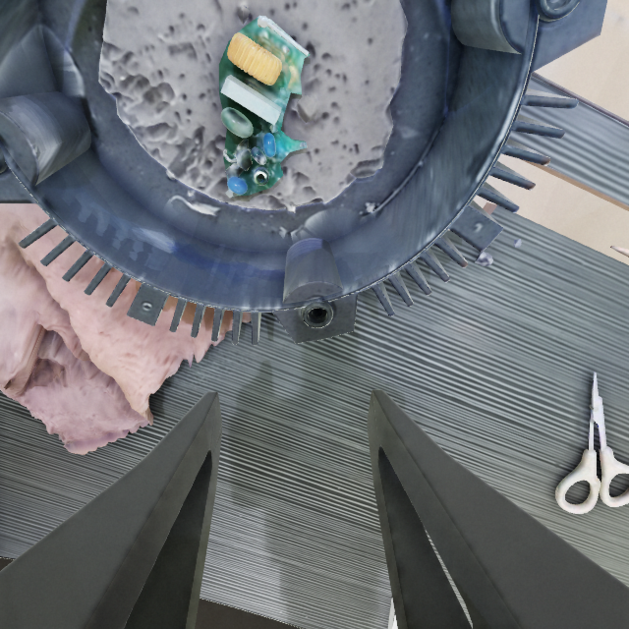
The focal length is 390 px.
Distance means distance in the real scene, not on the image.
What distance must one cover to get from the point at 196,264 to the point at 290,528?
189 millimetres

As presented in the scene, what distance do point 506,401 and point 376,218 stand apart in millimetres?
130

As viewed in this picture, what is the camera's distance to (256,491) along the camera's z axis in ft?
0.801

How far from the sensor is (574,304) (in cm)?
19.6

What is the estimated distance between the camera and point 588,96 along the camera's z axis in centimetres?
38.3

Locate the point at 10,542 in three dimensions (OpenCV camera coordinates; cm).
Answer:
(-20.3, 15.2, 26.4)

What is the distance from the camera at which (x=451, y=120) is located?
0.142 metres

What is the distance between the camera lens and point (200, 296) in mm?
142

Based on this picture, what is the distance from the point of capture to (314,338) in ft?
0.511

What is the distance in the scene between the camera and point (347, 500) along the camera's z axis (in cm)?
24.6

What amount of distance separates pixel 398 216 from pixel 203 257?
0.079 m

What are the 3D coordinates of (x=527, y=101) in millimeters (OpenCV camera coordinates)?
(60, -60, 110)

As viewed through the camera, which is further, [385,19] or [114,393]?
[114,393]

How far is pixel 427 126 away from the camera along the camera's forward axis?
147 millimetres

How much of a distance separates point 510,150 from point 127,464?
251mm

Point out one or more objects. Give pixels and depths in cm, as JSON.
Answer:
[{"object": "small cream handled scissors", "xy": [605, 452], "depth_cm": 22.3}, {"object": "small green circuit board", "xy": [261, 103], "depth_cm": 12.6}]

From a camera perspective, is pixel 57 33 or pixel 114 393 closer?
pixel 57 33
